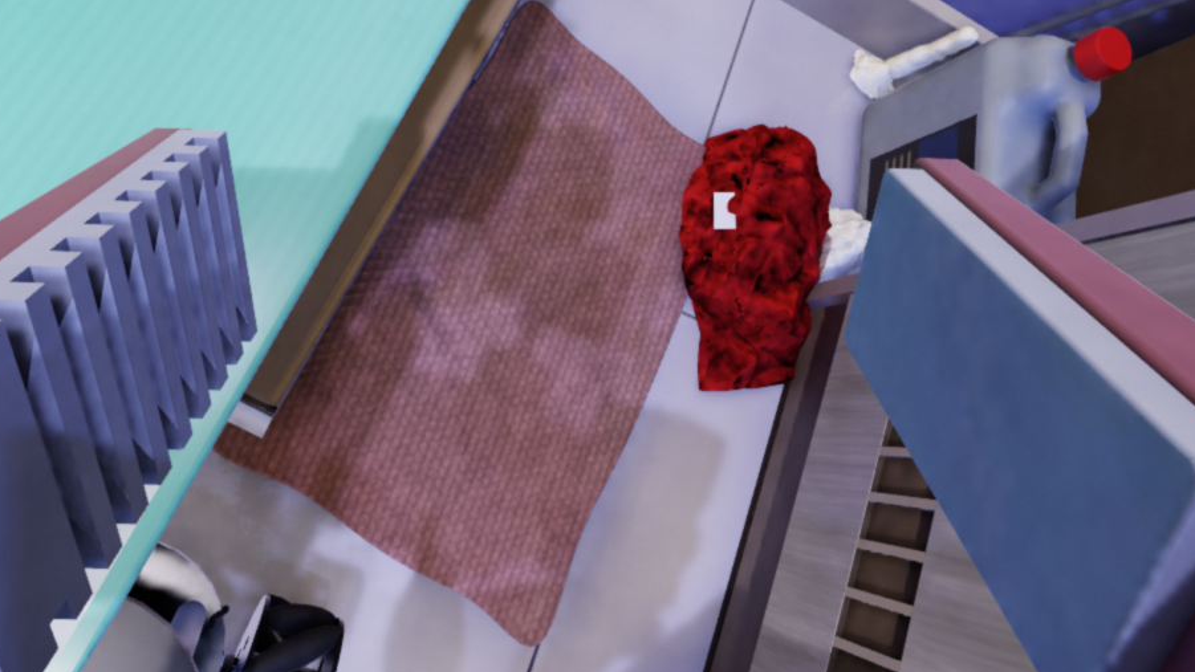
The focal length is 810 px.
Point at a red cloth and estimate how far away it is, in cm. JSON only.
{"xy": [739, 302], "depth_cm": 85.5}
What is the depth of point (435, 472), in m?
0.770
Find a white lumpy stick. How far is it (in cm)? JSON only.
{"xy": [870, 77], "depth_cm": 99.2}
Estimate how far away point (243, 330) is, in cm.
7.7
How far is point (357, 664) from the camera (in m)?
0.730
